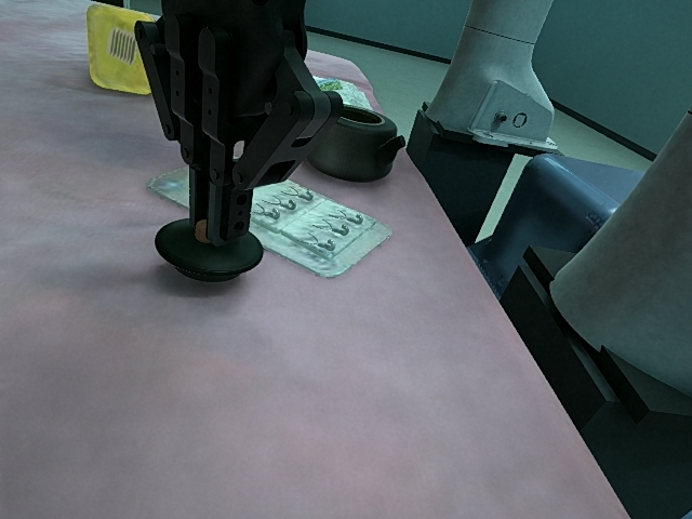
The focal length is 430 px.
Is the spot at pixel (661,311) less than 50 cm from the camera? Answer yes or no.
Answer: Yes.
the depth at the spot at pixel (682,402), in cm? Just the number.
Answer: 24.4
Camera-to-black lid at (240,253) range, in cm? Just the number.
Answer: 24.1
